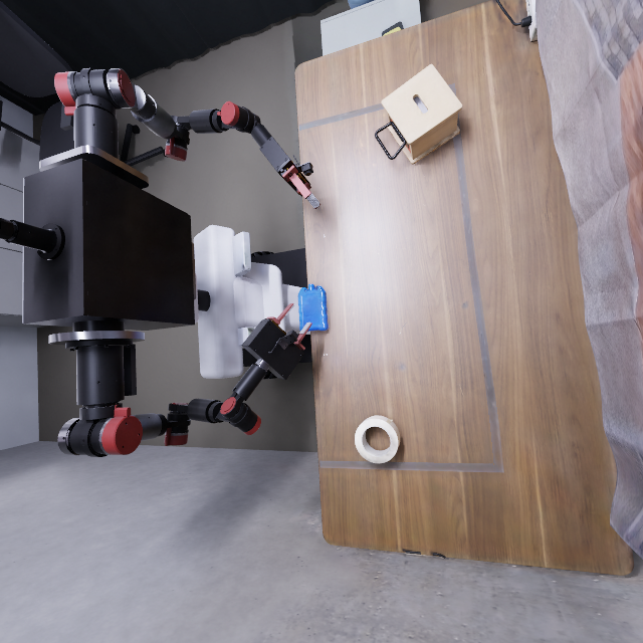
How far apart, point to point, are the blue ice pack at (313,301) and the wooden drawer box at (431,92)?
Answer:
around 62.0 cm
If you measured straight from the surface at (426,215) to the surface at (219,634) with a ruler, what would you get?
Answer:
around 108.5 cm
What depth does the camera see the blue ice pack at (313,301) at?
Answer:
around 104.4 cm
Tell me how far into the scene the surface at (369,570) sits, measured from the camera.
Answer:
around 88.1 cm
